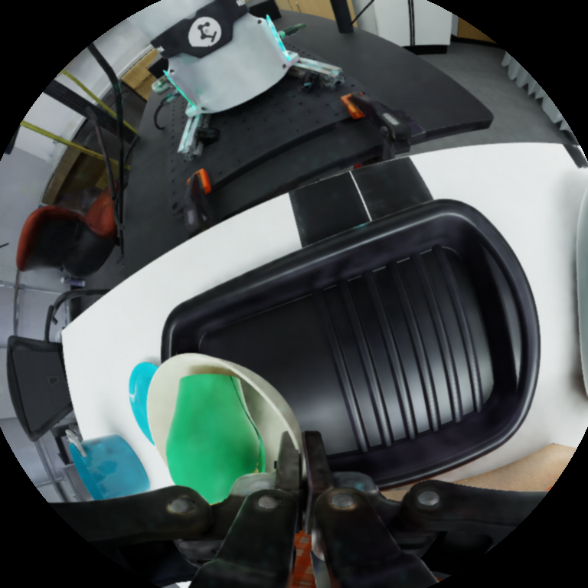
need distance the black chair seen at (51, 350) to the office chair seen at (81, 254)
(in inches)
~19.9 inches
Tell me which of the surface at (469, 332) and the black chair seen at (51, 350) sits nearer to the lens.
the surface at (469, 332)
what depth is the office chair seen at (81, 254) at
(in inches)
~29.2 inches
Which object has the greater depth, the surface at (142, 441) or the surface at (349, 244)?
the surface at (142, 441)
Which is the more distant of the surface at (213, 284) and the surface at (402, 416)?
the surface at (213, 284)
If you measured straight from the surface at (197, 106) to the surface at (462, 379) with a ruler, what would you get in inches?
~16.0 inches
